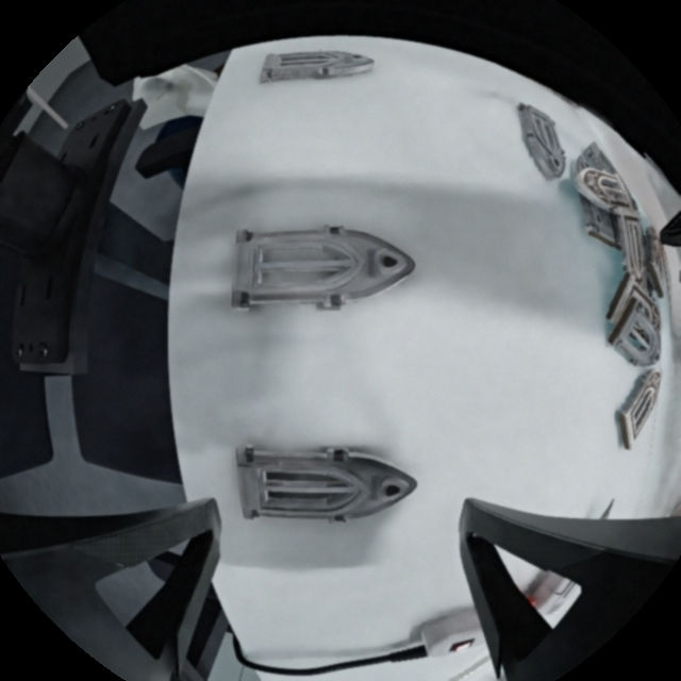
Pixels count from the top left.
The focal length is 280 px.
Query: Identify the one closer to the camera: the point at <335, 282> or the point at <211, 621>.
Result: The point at <335, 282>
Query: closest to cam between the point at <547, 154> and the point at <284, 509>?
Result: The point at <284, 509>
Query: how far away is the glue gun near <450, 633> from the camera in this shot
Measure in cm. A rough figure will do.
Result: About 9 centimetres
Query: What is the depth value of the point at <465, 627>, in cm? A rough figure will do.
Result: About 9 centimetres
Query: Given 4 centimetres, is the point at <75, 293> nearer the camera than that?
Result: No
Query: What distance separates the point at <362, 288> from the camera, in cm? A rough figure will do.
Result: About 11 centimetres
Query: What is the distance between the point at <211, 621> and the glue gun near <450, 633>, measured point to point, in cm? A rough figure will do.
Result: About 31 centimetres
